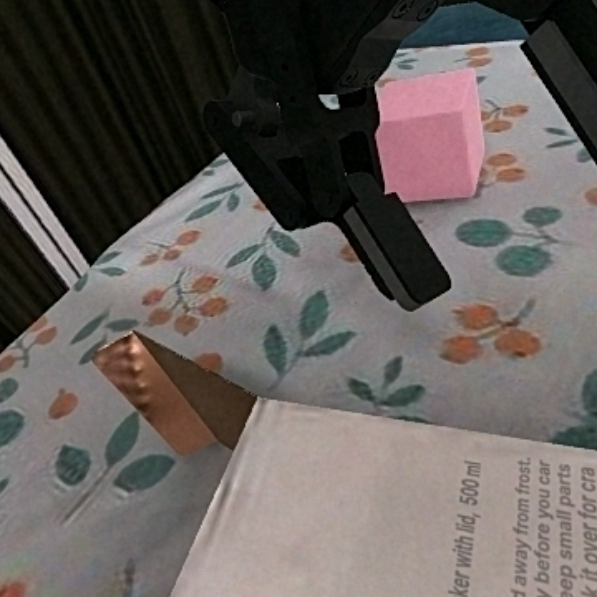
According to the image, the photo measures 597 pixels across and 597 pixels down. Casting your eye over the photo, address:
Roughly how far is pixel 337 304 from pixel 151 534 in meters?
0.176

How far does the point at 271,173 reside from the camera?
17.8 cm

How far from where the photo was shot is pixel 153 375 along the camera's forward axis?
227mm

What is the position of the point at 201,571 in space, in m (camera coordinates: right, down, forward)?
(-0.025, 0.072, 0.125)

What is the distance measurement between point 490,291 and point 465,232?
0.203ft

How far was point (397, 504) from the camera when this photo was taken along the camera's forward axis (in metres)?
0.125

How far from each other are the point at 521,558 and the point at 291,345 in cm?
21.4

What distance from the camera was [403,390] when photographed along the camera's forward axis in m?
0.267

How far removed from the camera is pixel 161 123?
2.681ft

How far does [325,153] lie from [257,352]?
0.591 feet

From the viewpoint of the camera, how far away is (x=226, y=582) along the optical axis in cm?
12.1

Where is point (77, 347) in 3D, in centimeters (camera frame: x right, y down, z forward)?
(-16.7, 3.8, 37.1)

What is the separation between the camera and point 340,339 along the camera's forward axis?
1.008 feet

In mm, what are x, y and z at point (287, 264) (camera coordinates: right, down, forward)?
(-9, -23, 380)

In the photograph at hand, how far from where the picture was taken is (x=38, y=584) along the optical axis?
23.4 centimetres

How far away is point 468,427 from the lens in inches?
9.49

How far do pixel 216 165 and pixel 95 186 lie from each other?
0.338 metres
